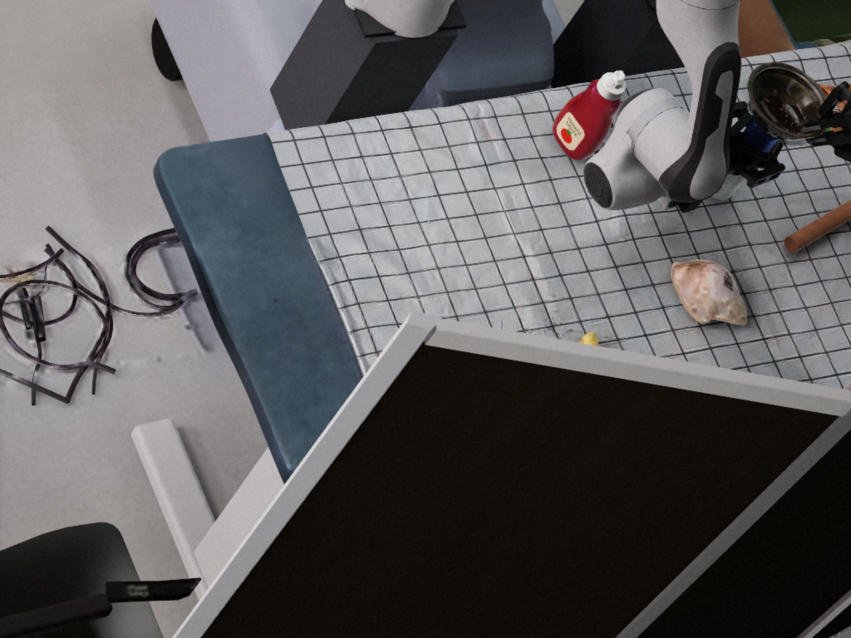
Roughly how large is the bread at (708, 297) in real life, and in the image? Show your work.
Real size ≈ 9.1 cm
Endpoints: (708, 260), (708, 321)
Size in pixels = 321 − 260 = 61 px
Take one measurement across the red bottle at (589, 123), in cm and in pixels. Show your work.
Real size ≈ 7.5 cm
Endpoints: (567, 102), (605, 137)
Size in pixels = √((605 − 567)² + (137 − 102)²) = 52 px
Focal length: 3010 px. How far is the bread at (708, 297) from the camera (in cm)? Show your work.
Distance from the camera = focal length × real size / size in pixels = 3010 × 9.1 / 61 = 449.0 cm
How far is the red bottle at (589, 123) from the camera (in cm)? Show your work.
Distance from the camera = focal length × real size / size in pixels = 3010 × 7.5 / 52 = 434.1 cm
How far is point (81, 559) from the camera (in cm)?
400.9
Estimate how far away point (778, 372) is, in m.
4.339
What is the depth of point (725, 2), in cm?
397.9
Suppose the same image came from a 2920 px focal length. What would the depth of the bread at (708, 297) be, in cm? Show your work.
Distance from the camera = focal length × real size / size in pixels = 2920 × 9.1 / 61 = 435.6 cm
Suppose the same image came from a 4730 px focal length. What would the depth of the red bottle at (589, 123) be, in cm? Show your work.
Distance from the camera = focal length × real size / size in pixels = 4730 × 7.5 / 52 = 682.2 cm
